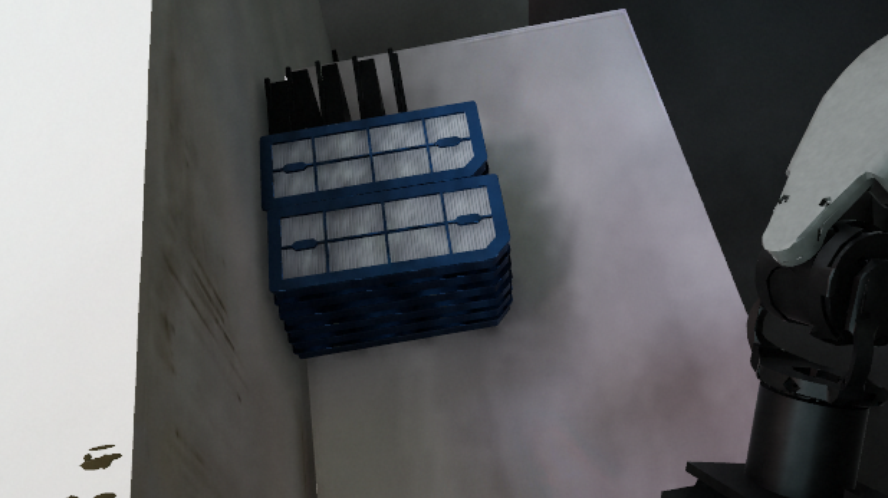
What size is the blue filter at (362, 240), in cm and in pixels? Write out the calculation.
True span ≈ 20.6 cm
Endpoints: (268, 255), (506, 218)
Span in the image = √((506 − 268)² + (255 − 218)²) = 241 px
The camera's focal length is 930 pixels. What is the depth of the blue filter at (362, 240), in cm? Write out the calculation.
Depth = focal length × true span / span in the image = 930 × 20.6 / 241 = 79.5 cm
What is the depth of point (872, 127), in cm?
50.8
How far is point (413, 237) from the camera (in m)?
0.796
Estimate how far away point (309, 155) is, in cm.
86.5
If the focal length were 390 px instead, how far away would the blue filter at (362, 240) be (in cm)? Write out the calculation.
Depth = focal length × true span / span in the image = 390 × 20.6 / 241 = 33.3 cm
